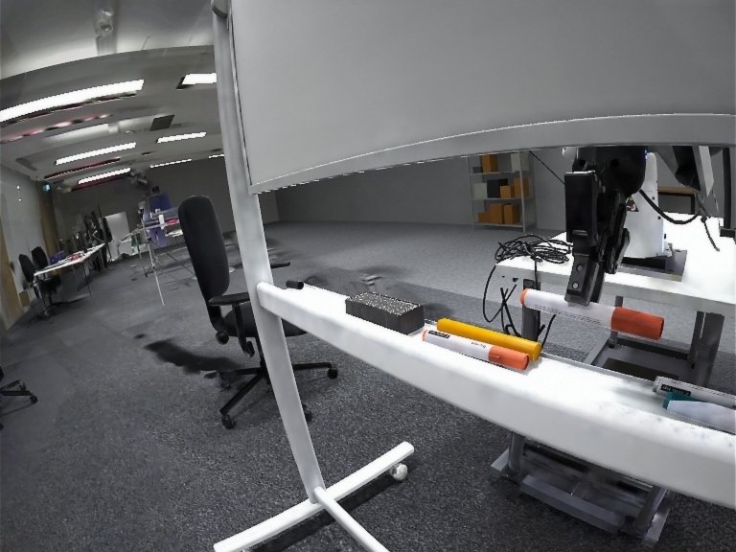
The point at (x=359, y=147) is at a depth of 376mm.
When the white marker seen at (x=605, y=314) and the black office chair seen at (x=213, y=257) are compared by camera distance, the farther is the black office chair.
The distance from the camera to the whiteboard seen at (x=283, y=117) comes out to 495mm.
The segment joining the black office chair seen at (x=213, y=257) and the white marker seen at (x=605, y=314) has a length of 1570mm.
